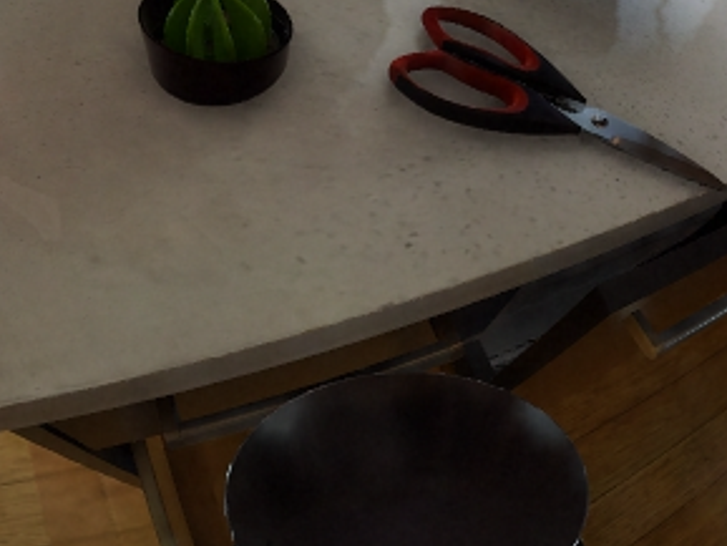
Point [1, 423] sits 222 mm from the camera.
Between point [715, 361] and point [275, 325], the nearer to the camera turns out to be point [275, 325].
By my estimate, point [456, 250] is 268 mm from the camera.
